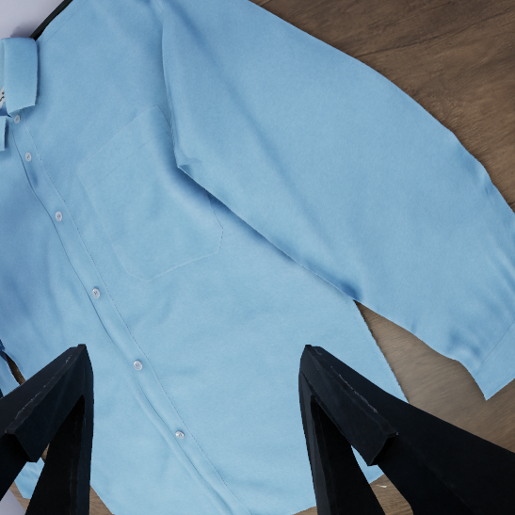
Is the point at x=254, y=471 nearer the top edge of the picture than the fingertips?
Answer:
No
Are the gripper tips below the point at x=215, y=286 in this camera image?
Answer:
Yes
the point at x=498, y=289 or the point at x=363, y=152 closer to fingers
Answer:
The point at x=363, y=152
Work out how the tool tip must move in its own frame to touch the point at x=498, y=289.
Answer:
Right: 9.2 in, then down: 1.9 in, then forward: 3.8 in
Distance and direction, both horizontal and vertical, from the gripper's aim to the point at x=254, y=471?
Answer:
Right: 1.9 in, then down: 10.8 in
